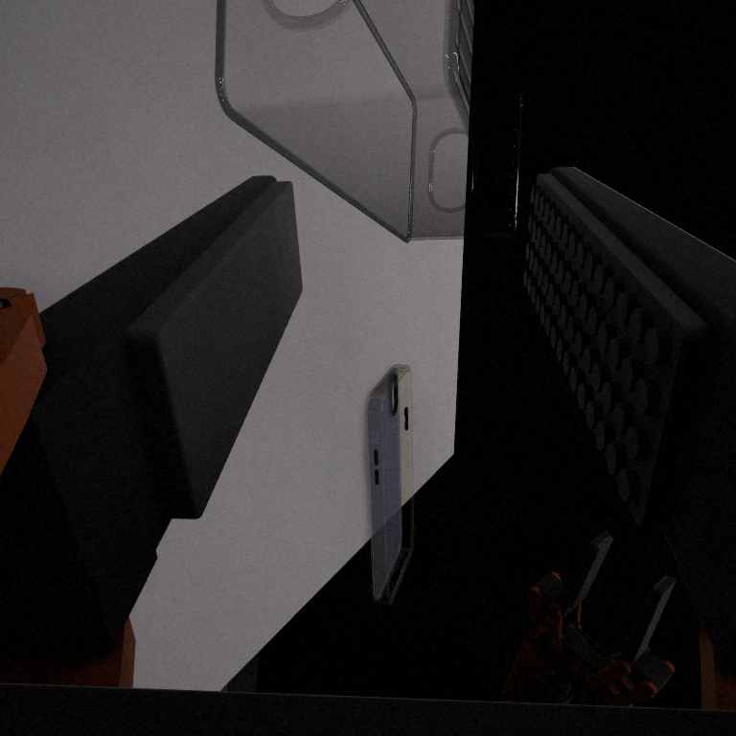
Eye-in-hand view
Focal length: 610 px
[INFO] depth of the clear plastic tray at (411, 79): 171mm
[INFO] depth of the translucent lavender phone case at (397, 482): 432mm
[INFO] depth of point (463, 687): 1601mm
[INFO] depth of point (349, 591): 1723mm
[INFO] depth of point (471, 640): 1596mm
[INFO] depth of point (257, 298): 80mm
